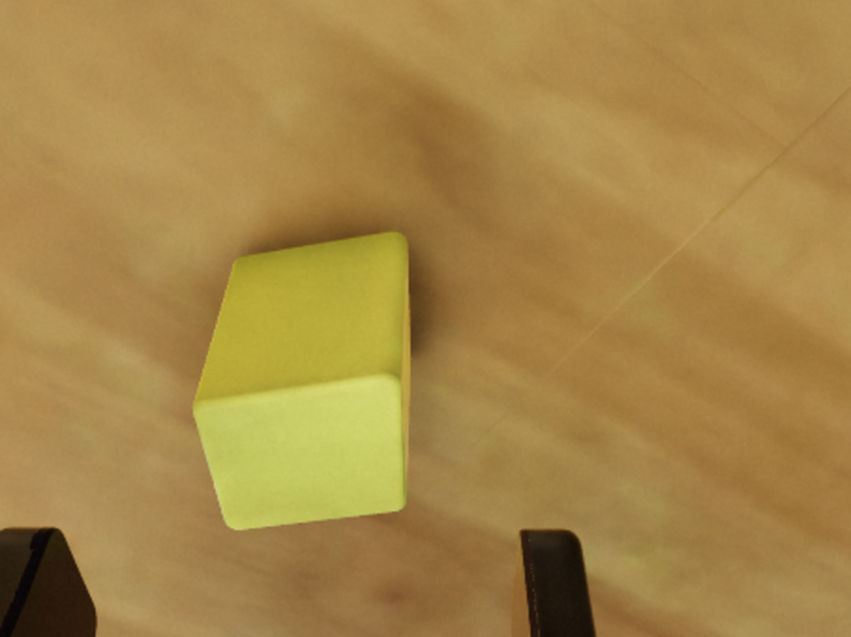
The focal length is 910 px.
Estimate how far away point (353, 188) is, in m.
0.139
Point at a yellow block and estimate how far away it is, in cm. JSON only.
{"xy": [298, 347], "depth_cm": 12.6}
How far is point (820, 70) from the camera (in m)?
0.127
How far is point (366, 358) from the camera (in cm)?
12.1
